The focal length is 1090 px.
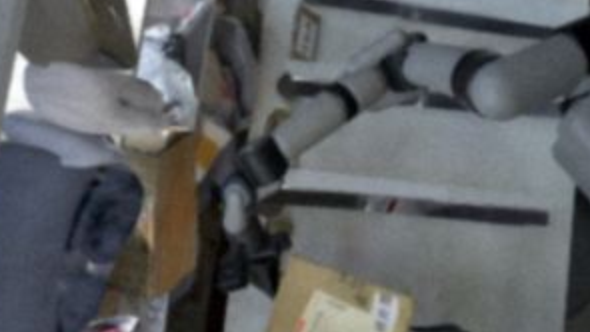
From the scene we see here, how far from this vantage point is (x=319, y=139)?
1641 mm

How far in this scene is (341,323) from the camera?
166.0 cm

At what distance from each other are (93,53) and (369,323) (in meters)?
0.594

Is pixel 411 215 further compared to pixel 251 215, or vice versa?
pixel 411 215

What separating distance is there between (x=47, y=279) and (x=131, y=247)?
0.913 feet

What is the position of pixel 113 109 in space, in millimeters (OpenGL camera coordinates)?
(-230, 72, -1370)

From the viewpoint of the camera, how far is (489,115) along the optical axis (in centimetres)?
144.9

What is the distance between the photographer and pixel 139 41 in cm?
146.8

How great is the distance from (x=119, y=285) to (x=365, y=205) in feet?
1.820

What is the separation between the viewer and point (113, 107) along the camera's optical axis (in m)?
1.372

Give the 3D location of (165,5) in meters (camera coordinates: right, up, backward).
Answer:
(-0.219, 0.270, -1.814)

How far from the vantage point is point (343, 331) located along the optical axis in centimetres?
165.6

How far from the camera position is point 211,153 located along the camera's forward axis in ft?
5.929

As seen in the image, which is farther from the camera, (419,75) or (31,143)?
(419,75)

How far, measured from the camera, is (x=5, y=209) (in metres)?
1.340

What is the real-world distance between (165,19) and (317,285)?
1.700 ft

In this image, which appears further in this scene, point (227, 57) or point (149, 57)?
point (227, 57)
